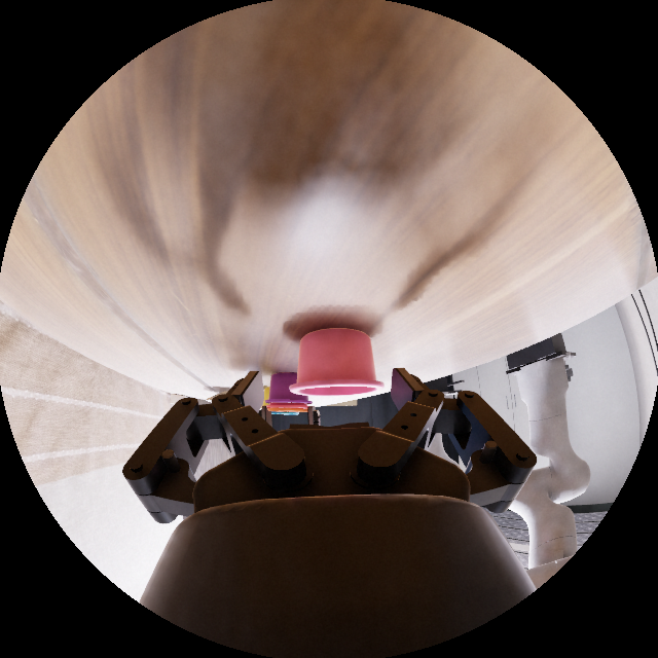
Input: How far from the tips of my gripper is point (197, 365)?
[A] 171.7 cm
[B] 22.6 cm
[C] 87.4 cm
[D] 44.5 cm
Output: B
Input: State the lateral offset of point (204, 351) with respect to the gripper tips.
[A] right: 13.0 cm
[B] left: 13.0 cm
Output: B
Input: In gripper-forward terms, how far away is point (364, 324) from the tips?
Output: 1.8 cm.
